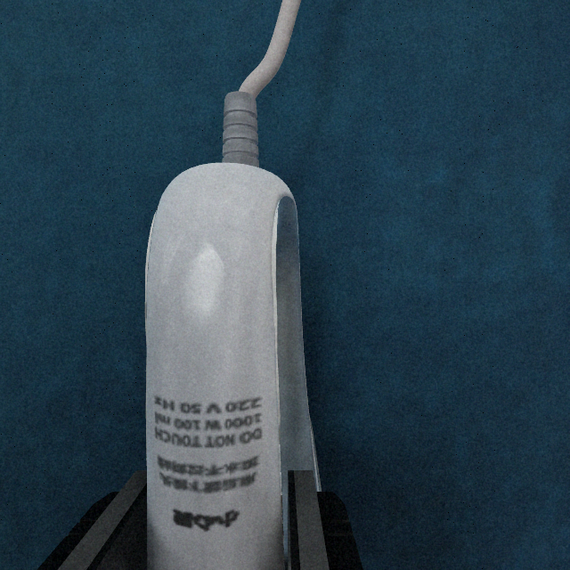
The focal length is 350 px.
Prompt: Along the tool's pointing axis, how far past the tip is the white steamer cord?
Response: 3.2 centimeters.

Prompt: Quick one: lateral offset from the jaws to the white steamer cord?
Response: Something like 1.4 centimeters right.

